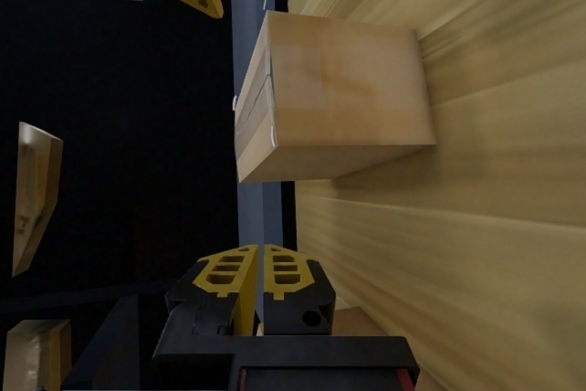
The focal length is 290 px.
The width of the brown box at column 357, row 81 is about 17.4 cm.
